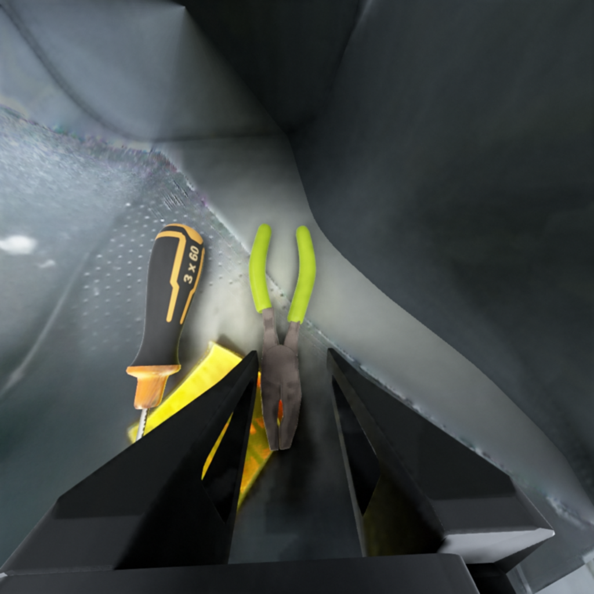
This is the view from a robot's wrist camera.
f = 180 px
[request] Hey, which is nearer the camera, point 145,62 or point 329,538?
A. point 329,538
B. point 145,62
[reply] A. point 329,538
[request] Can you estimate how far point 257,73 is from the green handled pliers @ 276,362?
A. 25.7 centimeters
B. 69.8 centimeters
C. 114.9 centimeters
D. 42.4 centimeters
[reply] A. 25.7 centimeters
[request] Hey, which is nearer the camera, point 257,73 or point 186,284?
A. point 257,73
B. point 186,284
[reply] B. point 186,284
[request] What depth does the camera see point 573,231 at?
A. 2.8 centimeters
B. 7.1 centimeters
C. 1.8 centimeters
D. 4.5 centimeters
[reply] B. 7.1 centimeters
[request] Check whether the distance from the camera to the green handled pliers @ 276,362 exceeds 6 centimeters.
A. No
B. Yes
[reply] B. Yes
